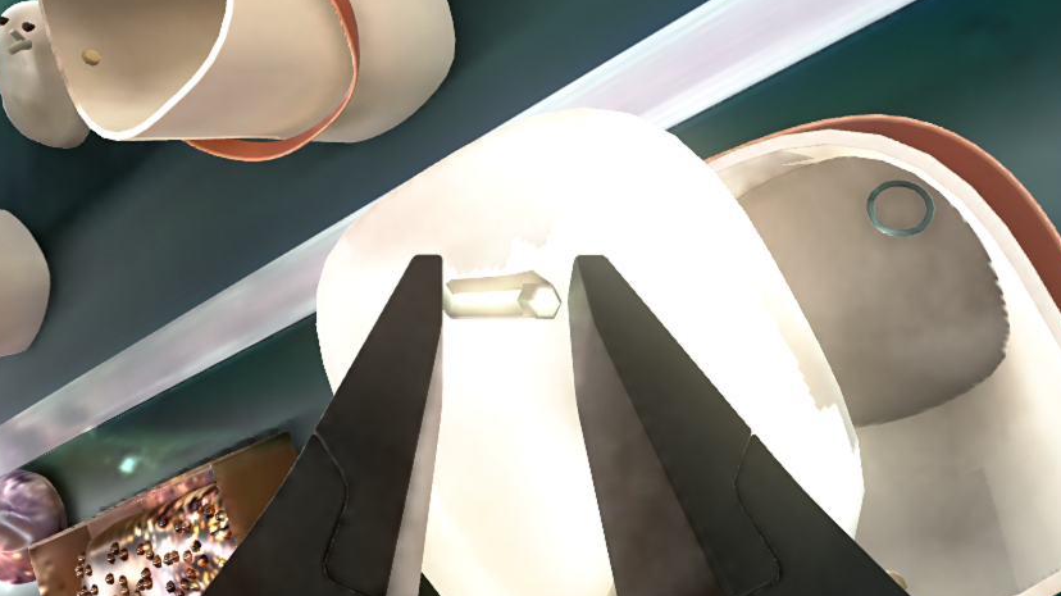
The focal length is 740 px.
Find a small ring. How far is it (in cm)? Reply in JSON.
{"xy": [909, 232], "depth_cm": 26.2}
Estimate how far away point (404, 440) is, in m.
0.074
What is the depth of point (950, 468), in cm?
20.7
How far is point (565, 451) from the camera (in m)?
0.122
